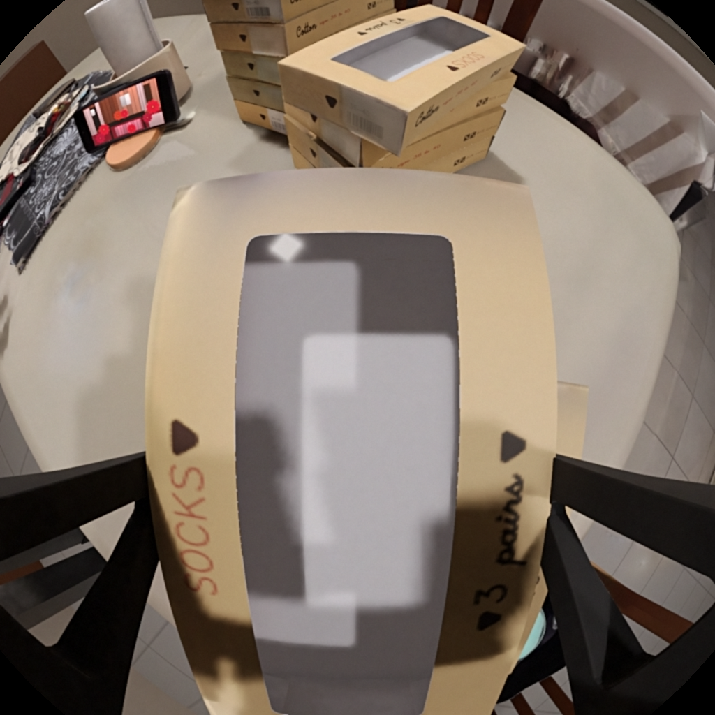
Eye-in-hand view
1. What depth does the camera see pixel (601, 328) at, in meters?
0.247
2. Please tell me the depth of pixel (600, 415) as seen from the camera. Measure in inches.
9.2
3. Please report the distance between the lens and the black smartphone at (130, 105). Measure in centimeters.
24.0
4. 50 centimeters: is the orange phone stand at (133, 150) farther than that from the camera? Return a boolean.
False
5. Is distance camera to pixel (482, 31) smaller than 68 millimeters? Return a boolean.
False
